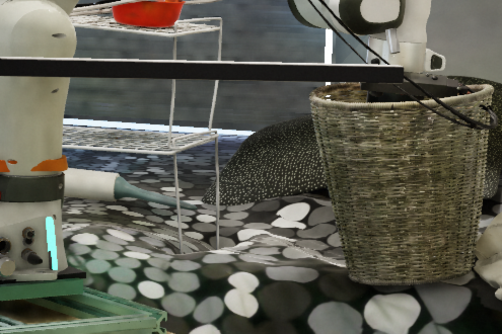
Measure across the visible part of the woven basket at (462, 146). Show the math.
True size ≈ 28.4 cm
Opposite edges: (399, 102), (399, 285)
Size in the image = 285 − 102 = 183 px
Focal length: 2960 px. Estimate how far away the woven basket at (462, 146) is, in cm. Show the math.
Depth = focal length × true size ÷ size in the image = 2960 × 28.4 ÷ 183 = 459.4 cm
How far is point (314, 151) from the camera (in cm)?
510.4
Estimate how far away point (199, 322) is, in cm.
442.1
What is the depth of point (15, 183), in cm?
410.7
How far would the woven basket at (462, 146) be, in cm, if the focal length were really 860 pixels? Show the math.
Depth = focal length × true size ÷ size in the image = 860 × 28.4 ÷ 183 = 133.5 cm
